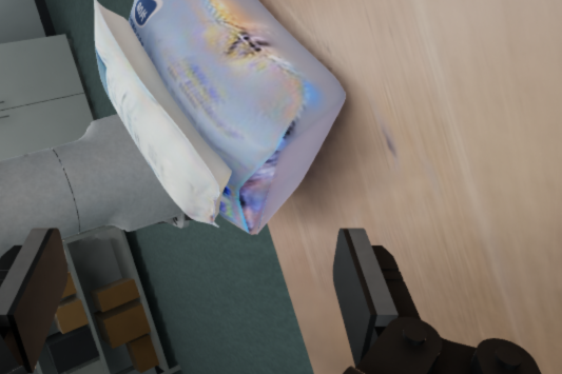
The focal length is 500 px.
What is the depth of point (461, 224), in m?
0.30
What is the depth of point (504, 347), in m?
0.11
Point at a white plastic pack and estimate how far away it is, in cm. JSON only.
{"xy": [187, 176], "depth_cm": 33.2}
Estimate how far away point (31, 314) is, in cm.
12.9
